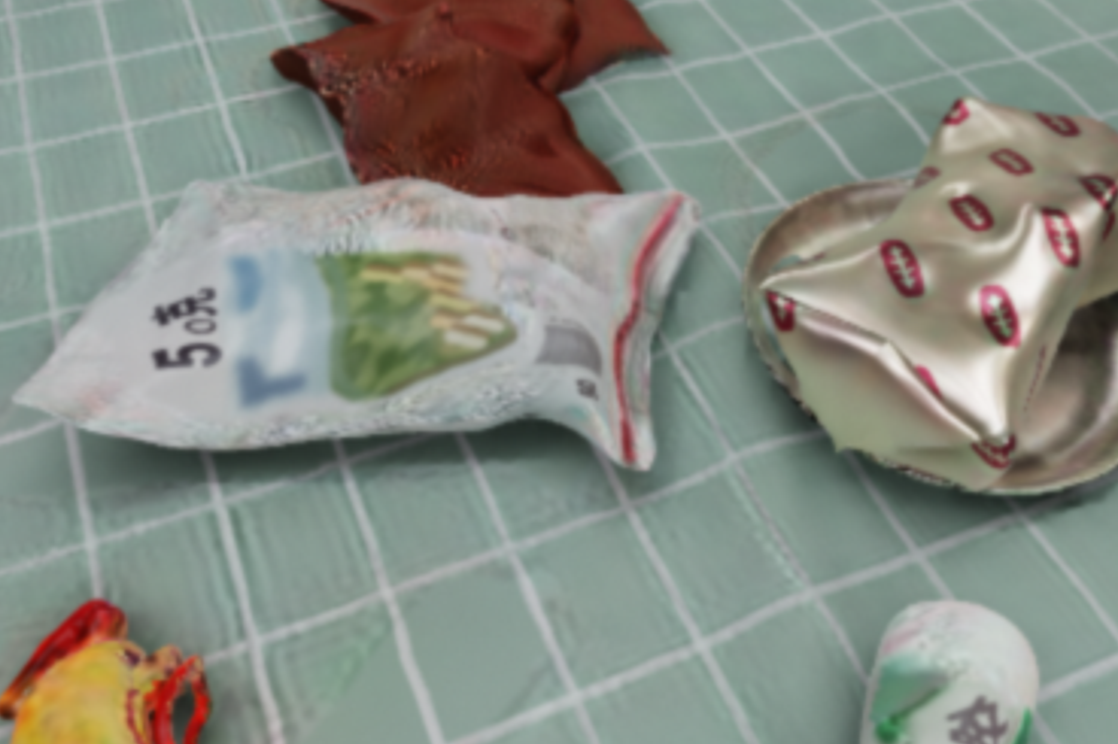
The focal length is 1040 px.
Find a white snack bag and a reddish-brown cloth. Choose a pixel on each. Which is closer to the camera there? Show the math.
White snack bag: pixel (390, 283), depth: about 32.1 cm
Reddish-brown cloth: pixel (493, 34), depth: about 42.6 cm
Compare the depths: 32.1 < 42.6
Closer to the camera: white snack bag
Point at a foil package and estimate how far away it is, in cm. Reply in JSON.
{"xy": [946, 396], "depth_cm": 28.9}
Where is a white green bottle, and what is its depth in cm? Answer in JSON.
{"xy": [943, 703], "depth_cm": 25.1}
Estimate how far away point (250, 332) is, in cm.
31.6
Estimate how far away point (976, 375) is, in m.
0.288
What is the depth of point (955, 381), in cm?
28.9
